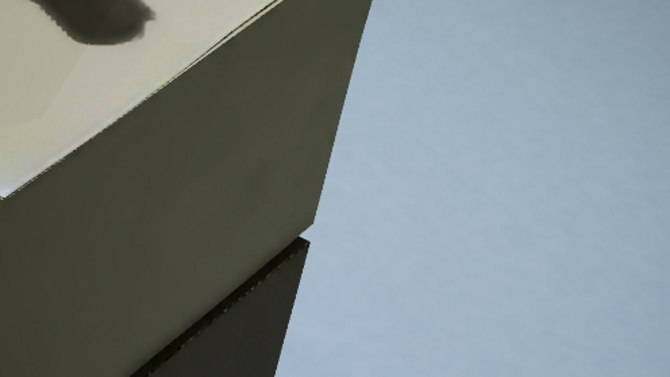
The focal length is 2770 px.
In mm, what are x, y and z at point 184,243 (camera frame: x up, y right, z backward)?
(-40, -108, -1990)

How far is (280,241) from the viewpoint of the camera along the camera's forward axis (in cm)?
217.0

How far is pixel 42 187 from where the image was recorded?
1.714m

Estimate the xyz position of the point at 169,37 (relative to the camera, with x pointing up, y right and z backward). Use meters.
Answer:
(0.101, -0.111, -1.858)

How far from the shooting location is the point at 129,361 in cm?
200.3

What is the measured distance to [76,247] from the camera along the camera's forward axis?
71.46 inches

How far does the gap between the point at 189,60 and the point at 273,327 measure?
43.8cm

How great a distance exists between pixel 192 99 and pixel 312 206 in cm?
34.7

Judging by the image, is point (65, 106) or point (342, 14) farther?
point (342, 14)

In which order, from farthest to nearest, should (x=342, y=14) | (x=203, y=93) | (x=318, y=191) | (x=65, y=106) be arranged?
(x=318, y=191) > (x=342, y=14) > (x=203, y=93) > (x=65, y=106)

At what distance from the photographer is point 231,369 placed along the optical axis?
2.185 meters

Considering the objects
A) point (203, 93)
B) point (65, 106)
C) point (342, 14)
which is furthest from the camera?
point (342, 14)

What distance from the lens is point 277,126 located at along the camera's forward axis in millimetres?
2044

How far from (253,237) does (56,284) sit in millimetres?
320

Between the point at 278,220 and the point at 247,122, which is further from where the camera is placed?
the point at 278,220

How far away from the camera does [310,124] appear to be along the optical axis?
2106 mm

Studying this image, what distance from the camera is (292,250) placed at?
219.1cm

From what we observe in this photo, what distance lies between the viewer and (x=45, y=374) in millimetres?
1875

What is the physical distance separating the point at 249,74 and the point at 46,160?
0.269 metres

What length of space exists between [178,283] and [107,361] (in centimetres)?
8.9

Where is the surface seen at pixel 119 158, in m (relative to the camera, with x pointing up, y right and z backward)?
(0.019, -0.140, -1.803)

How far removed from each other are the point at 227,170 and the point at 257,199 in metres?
0.088

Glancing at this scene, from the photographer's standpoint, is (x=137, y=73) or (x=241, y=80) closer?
(x=137, y=73)
